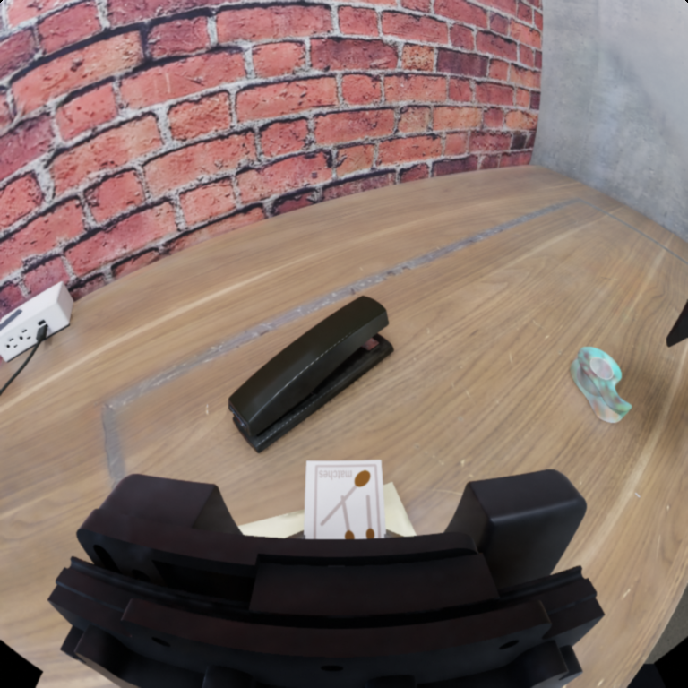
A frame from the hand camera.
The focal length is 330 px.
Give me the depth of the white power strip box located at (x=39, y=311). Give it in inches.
Roughly 12.9 in.
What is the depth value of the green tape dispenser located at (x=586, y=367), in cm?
Roughly 25.9 cm.
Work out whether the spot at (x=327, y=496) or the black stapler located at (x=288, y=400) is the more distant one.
The black stapler located at (x=288, y=400).
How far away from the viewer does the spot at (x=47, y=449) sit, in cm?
Roughly 23.3 cm.
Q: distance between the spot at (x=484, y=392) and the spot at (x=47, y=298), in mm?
Roughly 573 mm.
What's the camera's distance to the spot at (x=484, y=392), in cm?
Roughly 27.4 cm.
